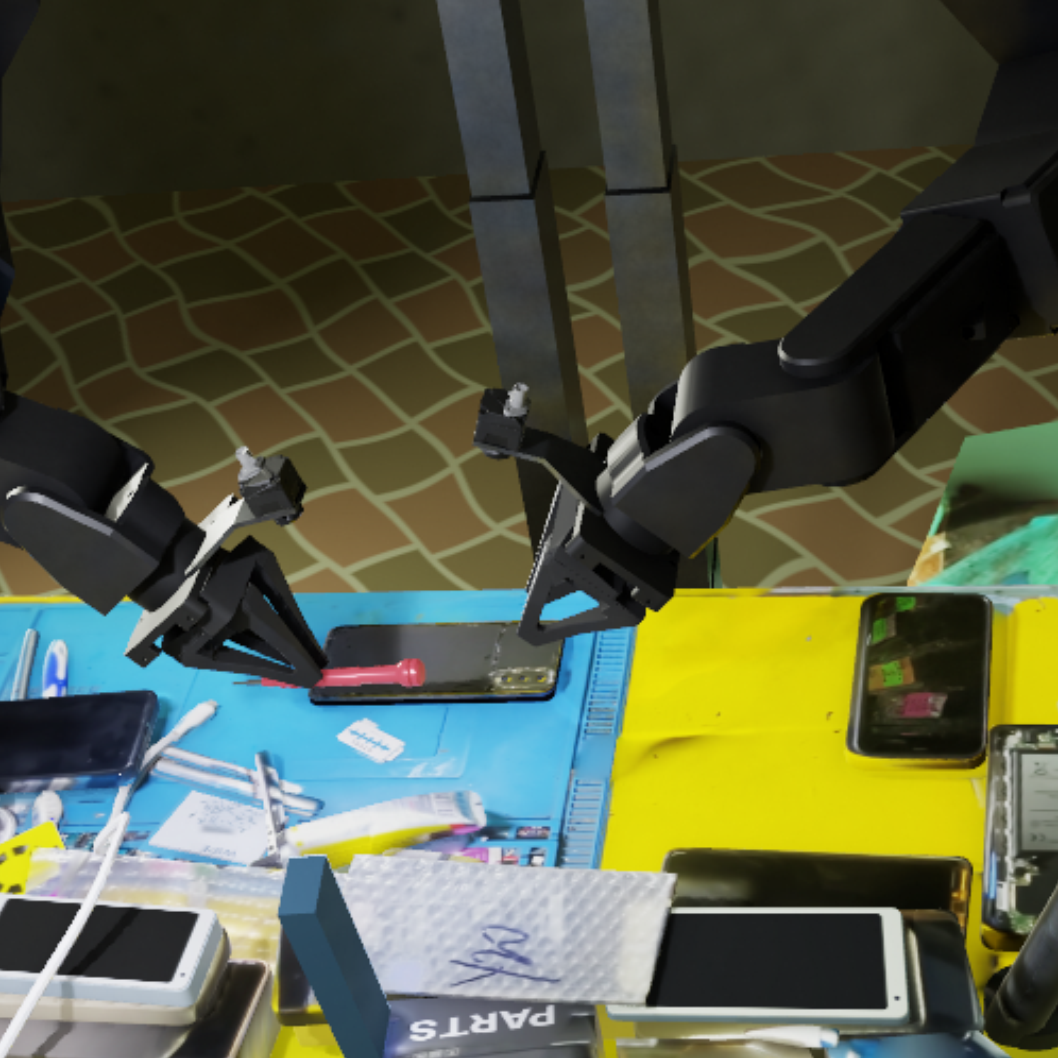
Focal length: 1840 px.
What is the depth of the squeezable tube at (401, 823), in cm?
110.2
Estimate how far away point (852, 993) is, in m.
0.926
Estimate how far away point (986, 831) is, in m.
1.059
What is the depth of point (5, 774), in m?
1.142
